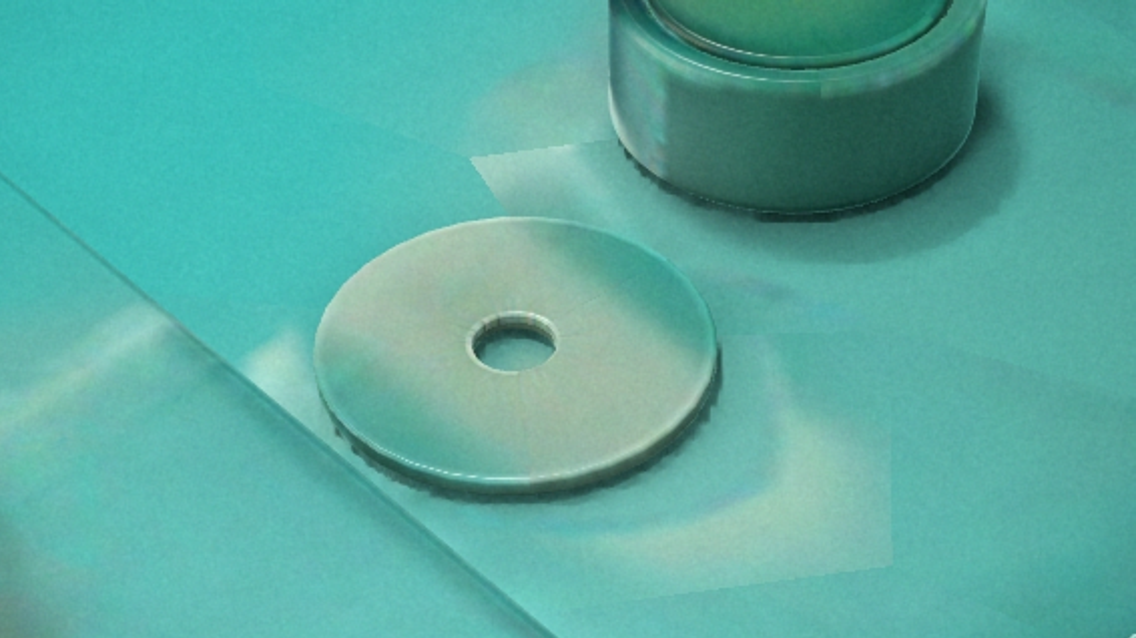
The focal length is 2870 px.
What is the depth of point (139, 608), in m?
0.244
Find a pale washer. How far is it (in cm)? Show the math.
Location: (424, 358)
Edge pixels: (313, 356), (716, 356)
Size in the image = 716 - 313 = 403 px
Physical size: about 3.8 cm
Depth = focal length * physical size / size in the image = 2870 * 3.8 / 403 = 27.1 cm
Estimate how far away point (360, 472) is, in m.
0.255
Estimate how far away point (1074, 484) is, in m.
0.255
